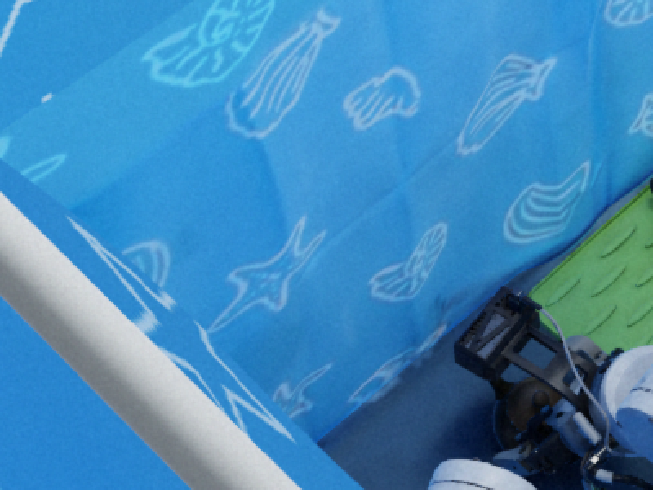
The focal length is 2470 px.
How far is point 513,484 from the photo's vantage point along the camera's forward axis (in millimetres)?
1590

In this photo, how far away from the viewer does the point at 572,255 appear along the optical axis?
2.10 metres

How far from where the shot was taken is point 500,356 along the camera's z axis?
1878 mm

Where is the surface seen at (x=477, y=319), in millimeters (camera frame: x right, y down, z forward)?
(115, 57, 1889)

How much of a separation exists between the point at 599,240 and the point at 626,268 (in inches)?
1.35

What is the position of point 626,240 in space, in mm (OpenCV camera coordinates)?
(254, -3, 2109)

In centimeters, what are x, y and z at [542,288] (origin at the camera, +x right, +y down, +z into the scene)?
(18.2, 3.7, 209.2)

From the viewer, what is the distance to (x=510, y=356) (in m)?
1.88

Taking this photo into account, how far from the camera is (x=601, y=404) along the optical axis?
1.83 m

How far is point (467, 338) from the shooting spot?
6.183 feet

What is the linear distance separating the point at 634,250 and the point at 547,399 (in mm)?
197

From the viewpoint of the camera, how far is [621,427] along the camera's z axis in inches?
70.21

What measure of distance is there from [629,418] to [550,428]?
0.18 meters

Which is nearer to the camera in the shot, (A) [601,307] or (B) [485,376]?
(B) [485,376]

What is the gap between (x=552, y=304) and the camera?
2083 mm

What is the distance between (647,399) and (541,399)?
22.8cm

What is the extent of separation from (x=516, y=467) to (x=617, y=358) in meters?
0.16

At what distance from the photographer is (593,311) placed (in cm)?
207.9

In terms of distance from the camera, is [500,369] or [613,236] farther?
[613,236]

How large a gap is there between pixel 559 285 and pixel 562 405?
19.0cm
